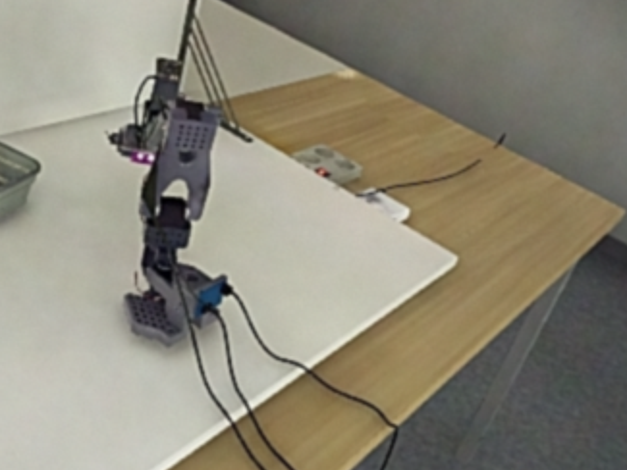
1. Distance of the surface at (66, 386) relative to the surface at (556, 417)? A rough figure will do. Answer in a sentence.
The distance is about 6 ft.
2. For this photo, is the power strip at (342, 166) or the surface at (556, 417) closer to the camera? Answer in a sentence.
The power strip at (342, 166) is nearer the lens.
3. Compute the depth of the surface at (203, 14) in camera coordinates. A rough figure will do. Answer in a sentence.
Its depth is about 7 ft.
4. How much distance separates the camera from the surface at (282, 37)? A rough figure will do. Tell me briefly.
Close to 7 ft.
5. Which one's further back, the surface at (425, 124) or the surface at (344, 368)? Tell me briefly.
The surface at (425, 124).
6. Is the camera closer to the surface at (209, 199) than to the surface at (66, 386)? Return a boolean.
False
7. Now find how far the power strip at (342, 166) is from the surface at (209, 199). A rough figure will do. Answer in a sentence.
They're about 1 ft apart.
